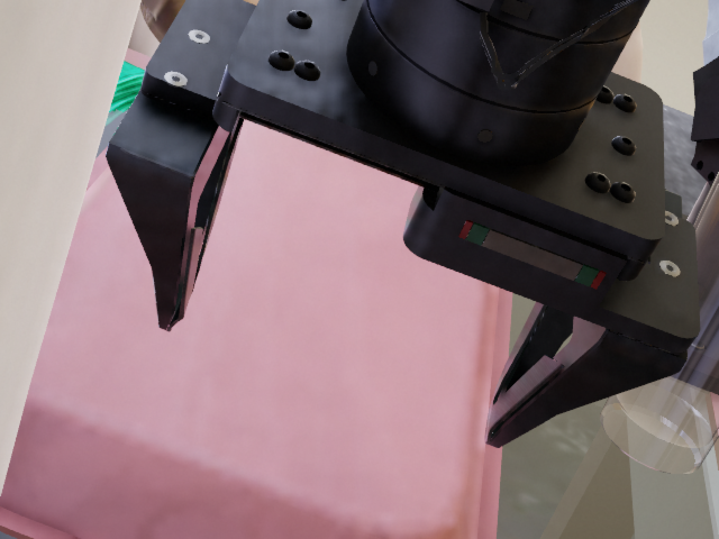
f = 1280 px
What distance is the point at [70, 515] from the camera at?

43.2 centimetres or so.

Looking at this photo, what's the depth of the point at [296, 385]?

I'd estimate 49.2 centimetres.

How far is the point at [233, 198] away from the point at [70, 515]?

roughly 21.8 centimetres

Verify: the point at [378, 517] has smaller depth from the camera than the point at [546, 112]. True or false?

false

